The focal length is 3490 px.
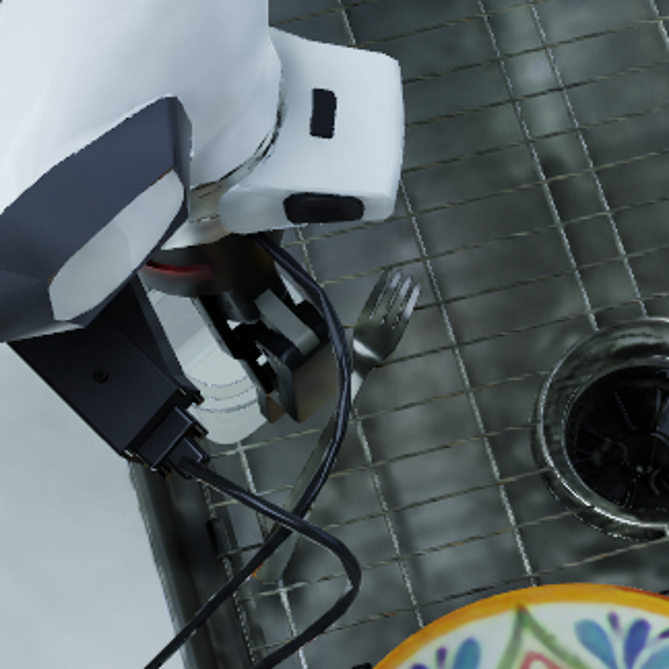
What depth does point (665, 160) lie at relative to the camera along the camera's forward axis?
73.65 inches

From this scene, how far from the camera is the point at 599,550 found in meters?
1.773

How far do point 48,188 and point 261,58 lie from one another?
0.111 metres

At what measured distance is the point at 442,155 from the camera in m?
1.874

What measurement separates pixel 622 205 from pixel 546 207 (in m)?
0.041

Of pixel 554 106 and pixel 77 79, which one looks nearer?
pixel 77 79

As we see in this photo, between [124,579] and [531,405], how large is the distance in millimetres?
373

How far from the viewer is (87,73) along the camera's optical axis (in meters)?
1.194

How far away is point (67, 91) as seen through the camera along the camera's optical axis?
1193 millimetres

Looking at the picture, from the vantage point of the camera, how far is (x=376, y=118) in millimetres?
1329

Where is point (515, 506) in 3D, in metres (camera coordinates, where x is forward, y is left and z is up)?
(1.783, -0.092, -0.088)

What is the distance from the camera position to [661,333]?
1.828 meters

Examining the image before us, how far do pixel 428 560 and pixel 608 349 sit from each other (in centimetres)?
15.4

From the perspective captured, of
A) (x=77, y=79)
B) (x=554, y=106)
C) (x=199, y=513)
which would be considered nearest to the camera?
(x=77, y=79)

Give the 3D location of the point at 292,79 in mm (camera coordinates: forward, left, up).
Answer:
(1329, 16, 97)

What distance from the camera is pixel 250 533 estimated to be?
1769mm
